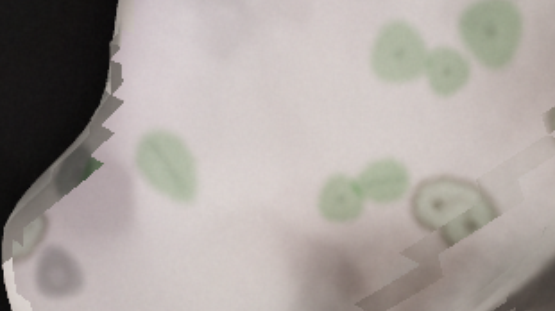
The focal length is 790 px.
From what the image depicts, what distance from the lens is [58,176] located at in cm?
21.8

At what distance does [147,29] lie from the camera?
0.207m

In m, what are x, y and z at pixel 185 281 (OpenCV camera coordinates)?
(-0.024, 0.033, 0.207)

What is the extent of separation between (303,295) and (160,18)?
0.269 feet

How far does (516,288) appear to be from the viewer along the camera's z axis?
21.6cm

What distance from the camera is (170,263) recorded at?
20.6 cm

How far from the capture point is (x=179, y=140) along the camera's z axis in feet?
0.668

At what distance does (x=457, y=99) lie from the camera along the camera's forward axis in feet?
0.700

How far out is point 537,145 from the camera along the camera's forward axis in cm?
20.7

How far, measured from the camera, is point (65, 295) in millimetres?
205

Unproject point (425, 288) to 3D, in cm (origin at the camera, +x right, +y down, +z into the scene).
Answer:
(3.7, 3.4, 20.0)

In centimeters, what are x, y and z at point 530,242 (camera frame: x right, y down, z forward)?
(6.3, 2.2, 20.2)

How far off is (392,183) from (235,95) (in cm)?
4.8

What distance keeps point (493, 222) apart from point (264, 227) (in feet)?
0.190

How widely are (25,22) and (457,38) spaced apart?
0.127 m

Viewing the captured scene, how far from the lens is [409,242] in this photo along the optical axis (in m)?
0.208
